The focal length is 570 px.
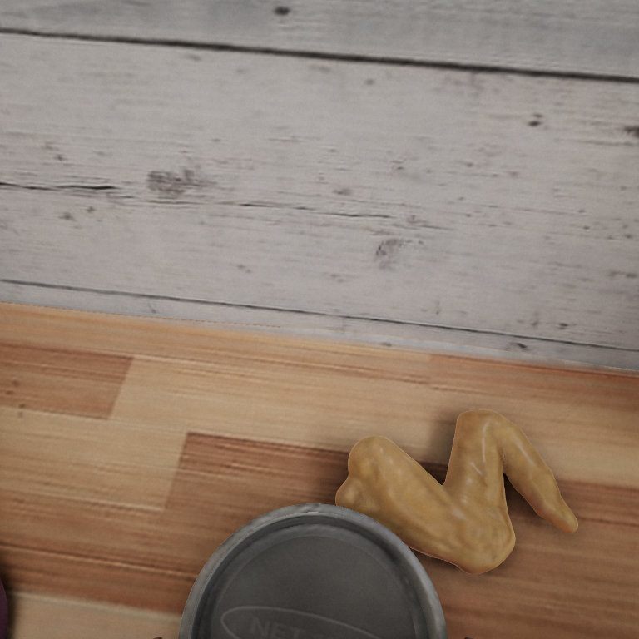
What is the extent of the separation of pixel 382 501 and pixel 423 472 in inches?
0.67

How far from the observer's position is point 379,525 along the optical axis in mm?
157

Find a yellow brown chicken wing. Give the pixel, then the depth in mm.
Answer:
(480, 458), 187 mm

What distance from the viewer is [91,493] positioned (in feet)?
0.638

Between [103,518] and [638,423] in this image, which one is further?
[638,423]

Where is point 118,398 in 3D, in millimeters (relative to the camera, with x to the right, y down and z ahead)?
(-77, 31, 218)

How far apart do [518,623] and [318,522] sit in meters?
0.069

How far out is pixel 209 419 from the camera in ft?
0.699

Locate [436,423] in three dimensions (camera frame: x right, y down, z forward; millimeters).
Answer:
(44, 39, 213)

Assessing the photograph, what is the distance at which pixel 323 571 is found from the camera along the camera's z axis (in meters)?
0.156

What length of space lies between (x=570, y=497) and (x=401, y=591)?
0.078 meters

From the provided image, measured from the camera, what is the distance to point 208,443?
0.678 feet

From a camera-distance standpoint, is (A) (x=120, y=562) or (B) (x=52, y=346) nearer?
(A) (x=120, y=562)

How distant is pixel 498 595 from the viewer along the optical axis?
6.91 inches

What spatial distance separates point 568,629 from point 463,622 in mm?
31

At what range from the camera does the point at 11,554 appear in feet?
0.595

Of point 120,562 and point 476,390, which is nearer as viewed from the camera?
point 120,562

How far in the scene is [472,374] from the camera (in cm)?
22.7
